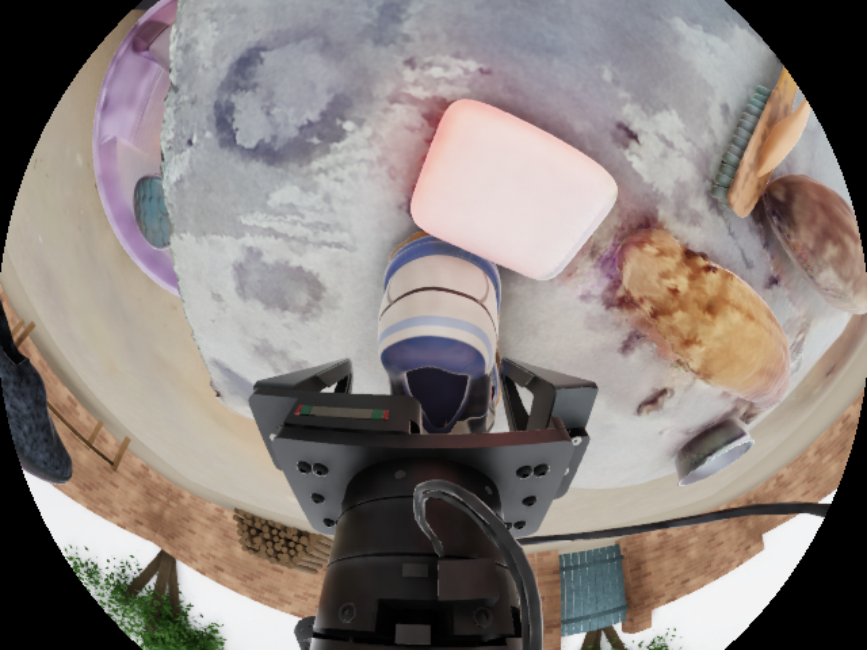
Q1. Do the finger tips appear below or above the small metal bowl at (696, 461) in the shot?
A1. above

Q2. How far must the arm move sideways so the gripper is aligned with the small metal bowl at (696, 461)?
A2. 0.365 m right

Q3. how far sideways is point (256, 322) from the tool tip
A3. 0.132 m left

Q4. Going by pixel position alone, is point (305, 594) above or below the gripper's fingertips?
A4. below

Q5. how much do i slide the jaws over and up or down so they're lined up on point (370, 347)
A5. 0.041 m left, then 0.003 m up

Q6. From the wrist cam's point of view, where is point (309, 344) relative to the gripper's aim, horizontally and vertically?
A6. 0.090 m left, then 0.003 m up

